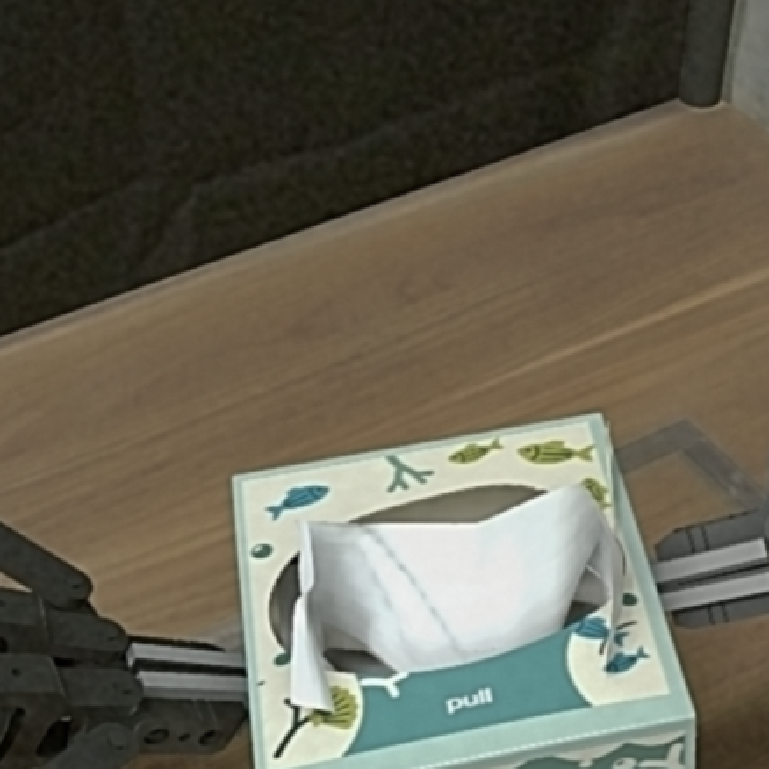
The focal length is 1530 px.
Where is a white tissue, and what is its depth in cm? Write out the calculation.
Position in the image: (360, 576)
Opposite edges: (293, 619), (623, 575)
Apparent span = sqrt((623 - 293)^2 + (619 - 575)^2) = 333 px
Physical span ≈ 8.3 cm
Distance from the camera = focal length * physical span / apparent span = 1530 * 8.3 / 333 = 38.1 cm
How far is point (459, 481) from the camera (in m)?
0.442
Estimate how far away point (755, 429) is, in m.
0.781
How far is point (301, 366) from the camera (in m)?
0.810
